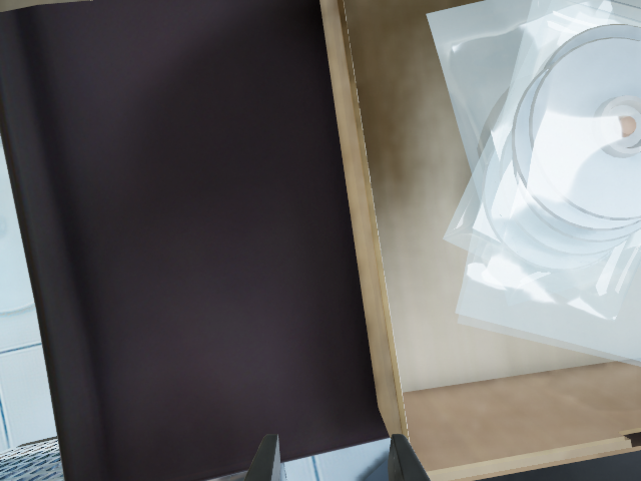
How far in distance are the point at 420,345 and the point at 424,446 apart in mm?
62

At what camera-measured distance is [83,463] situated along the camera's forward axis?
212 millimetres

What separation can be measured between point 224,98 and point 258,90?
0.017 meters

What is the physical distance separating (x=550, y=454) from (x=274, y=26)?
21.1 centimetres

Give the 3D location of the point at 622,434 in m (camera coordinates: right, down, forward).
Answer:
(0.101, 0.065, 0.153)

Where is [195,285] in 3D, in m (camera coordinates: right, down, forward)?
(-0.059, 0.021, 0.217)

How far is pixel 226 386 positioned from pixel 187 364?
21mm

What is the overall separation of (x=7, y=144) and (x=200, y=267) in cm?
10.6

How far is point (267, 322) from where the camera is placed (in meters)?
0.218

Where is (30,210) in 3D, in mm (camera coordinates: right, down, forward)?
(-135, -14, 214)

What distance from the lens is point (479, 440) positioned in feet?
0.529

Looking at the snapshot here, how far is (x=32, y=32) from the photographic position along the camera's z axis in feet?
0.711

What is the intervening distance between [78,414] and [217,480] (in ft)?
0.362

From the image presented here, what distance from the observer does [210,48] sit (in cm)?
22.1

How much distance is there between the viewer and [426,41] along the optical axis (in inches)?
8.73

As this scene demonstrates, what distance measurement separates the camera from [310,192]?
22.1 centimetres

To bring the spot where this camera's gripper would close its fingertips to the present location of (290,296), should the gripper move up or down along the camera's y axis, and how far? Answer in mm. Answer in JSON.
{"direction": "up", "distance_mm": 27}

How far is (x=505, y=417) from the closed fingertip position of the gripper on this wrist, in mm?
90

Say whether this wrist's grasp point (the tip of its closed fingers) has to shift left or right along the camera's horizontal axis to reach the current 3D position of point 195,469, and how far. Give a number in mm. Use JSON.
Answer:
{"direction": "left", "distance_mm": 62}

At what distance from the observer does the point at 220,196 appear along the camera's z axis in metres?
0.219

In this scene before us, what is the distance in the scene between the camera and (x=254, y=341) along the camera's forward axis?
21.8 cm

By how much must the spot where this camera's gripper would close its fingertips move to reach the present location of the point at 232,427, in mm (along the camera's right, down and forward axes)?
(-45, 34, 98)
